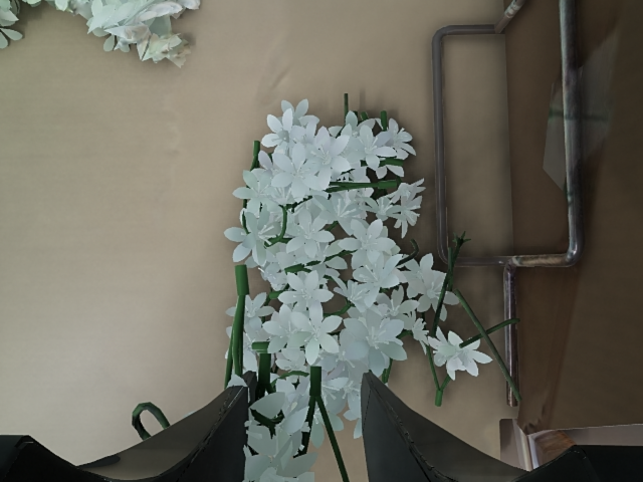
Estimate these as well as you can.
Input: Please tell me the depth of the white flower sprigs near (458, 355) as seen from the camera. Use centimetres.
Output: Roughly 23.6 centimetres from the viewpoint.
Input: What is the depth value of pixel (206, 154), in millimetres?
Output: I'd estimate 269 millimetres.
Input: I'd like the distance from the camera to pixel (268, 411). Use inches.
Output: Roughly 5.0 inches from the viewpoint.
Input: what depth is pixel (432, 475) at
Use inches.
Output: I'd say 2.7 inches.
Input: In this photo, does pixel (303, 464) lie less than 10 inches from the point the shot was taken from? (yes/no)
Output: yes
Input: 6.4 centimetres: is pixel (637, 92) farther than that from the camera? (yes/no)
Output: yes
